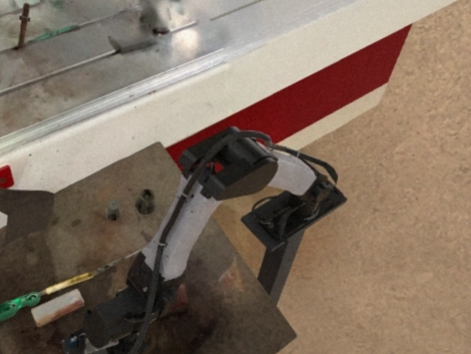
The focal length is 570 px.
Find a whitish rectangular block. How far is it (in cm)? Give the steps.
Location: (66, 306)
Opposite edges: (34, 318), (81, 296)
Apparent size = sqrt((81 - 34)^2 + (318 - 296)^2) = 52 px
Real size ≈ 9.6 cm
Depth = focal length * real size / apparent size = 570 * 9.6 / 52 = 105.2 cm
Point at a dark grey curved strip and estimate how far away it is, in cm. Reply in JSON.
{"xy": [38, 211], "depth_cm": 101.8}
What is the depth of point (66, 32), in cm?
126.4
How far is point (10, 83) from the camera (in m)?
1.139
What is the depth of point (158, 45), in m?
1.269
